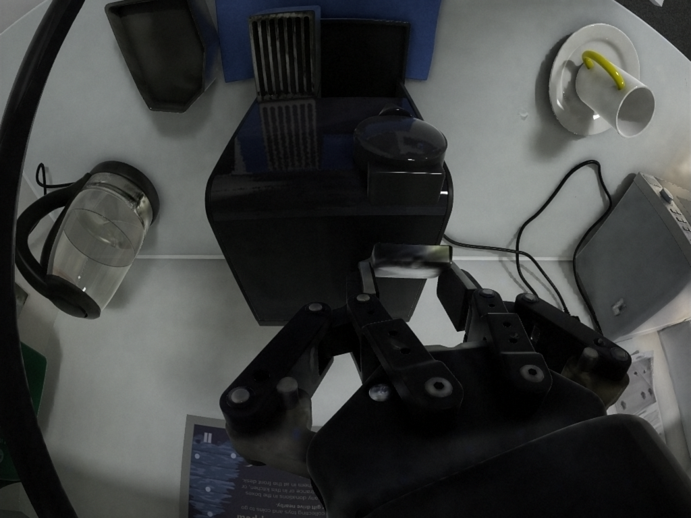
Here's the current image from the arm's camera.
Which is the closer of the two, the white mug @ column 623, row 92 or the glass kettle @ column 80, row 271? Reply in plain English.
Of the glass kettle @ column 80, row 271 and the white mug @ column 623, row 92, the one nearer the lens is the white mug.

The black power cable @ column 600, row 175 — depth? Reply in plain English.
The distance between the lens and the black power cable @ column 600, row 175 is 42.9 cm.

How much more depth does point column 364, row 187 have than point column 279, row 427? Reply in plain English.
Subtracting the depth of point column 279, row 427 from that of point column 364, row 187 gives 11.9 cm.

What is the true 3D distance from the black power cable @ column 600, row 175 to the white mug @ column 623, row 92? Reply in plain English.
The distance from the black power cable @ column 600, row 175 to the white mug @ column 623, row 92 is 26.6 cm.

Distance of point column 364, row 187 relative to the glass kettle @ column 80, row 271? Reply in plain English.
The vector from the glass kettle @ column 80, row 271 to point column 364, row 187 has a length of 39.7 cm.

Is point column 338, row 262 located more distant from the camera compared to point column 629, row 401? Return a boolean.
false

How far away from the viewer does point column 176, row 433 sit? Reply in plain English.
Seen from the camera, point column 176, row 433 lies at a depth of 39.3 cm.

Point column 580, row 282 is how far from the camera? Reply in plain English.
Seen from the camera, point column 580, row 282 lies at a depth of 60.5 cm.

